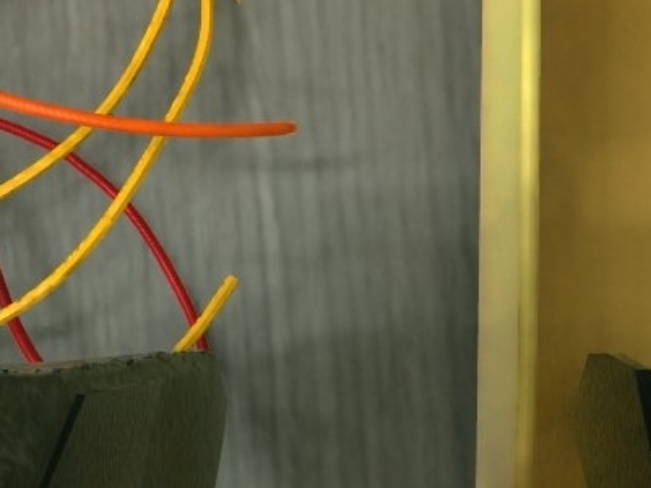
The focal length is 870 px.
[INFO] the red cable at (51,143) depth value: 14.3 centimeters
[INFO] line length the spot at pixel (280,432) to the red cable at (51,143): 5.9 centimeters
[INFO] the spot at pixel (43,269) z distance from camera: 14.4 centimeters
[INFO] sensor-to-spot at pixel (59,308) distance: 14.4 centimeters
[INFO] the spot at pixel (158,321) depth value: 14.2 centimeters
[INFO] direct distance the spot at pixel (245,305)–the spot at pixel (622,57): 7.1 centimeters
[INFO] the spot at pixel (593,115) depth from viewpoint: 13.2 centimeters
